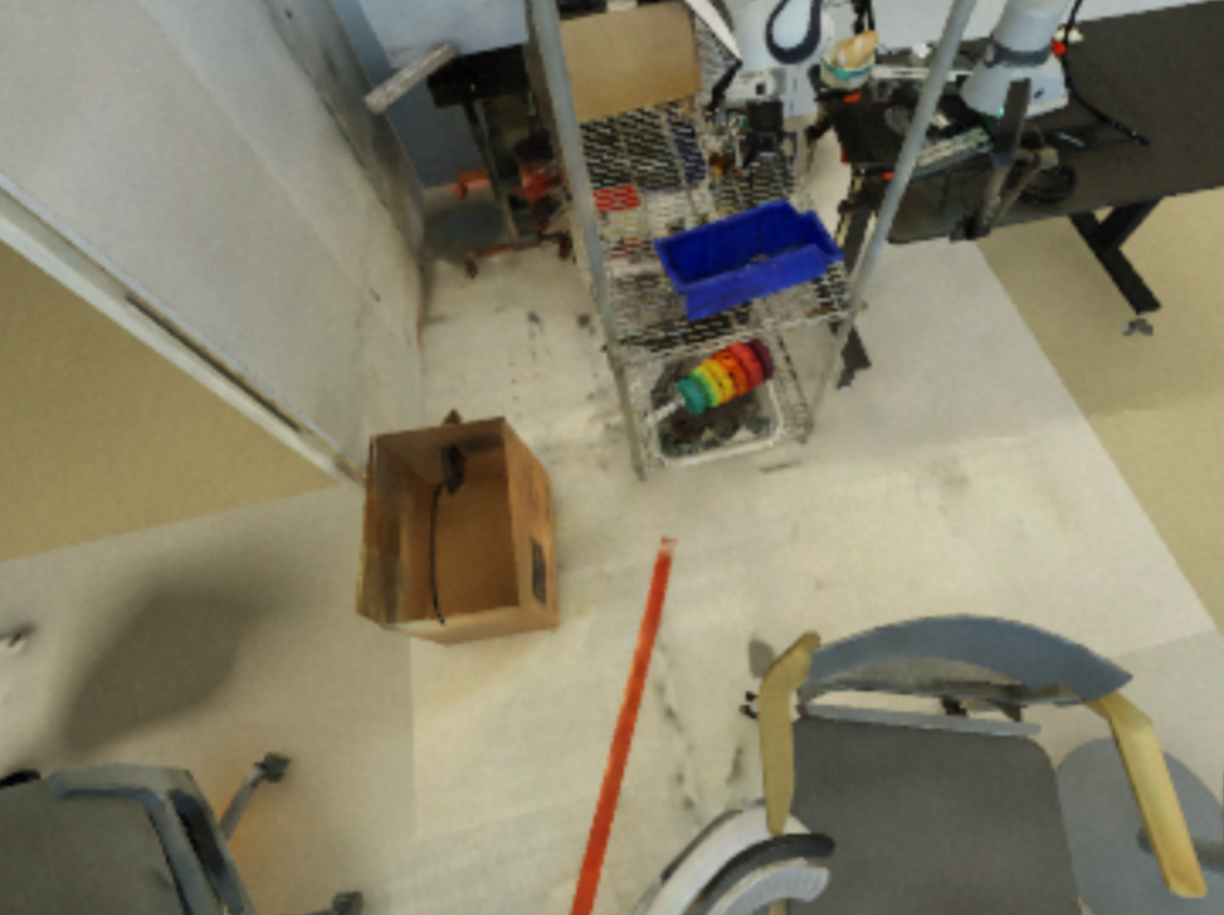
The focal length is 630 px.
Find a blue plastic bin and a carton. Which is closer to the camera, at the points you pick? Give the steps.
Blue plastic bin: pixel (717, 252), depth ≈ 130.0 cm
Carton: pixel (472, 581), depth ≈ 160.4 cm
Depths: 130.0 < 160.4
Closer: blue plastic bin
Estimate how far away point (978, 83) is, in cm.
137.6
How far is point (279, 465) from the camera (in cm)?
195.4
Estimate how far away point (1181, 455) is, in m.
1.828
